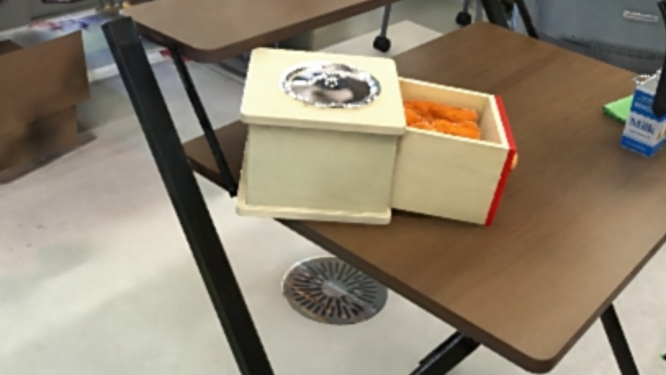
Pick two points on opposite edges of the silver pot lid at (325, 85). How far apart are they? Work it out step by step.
True span: about 9.7 cm
Edge pixels: (280, 85), (379, 85)
Span in the image = 379 - 280 = 99 px
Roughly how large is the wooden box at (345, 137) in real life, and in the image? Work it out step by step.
True span: about 24.6 cm
Edge pixels: (248, 131), (515, 148)
Span in the image = sqrt((515 - 248)^2 + (148 - 131)^2) = 268 px
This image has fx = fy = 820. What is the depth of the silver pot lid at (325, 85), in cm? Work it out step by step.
Distance = focal length * true span / span in the image = 820 * 9.7 / 99 = 80.3 cm
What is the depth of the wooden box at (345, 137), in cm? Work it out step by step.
Distance = focal length * true span / span in the image = 820 * 24.6 / 268 = 75.3 cm
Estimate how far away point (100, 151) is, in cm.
219.1
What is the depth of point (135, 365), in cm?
153.1
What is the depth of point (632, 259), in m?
0.772
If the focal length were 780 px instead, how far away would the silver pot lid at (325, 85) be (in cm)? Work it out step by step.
Distance = focal length * true span / span in the image = 780 * 9.7 / 99 = 76.4 cm
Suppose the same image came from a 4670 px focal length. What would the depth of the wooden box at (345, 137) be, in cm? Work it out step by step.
Distance = focal length * true span / span in the image = 4670 * 24.6 / 268 = 428.7 cm
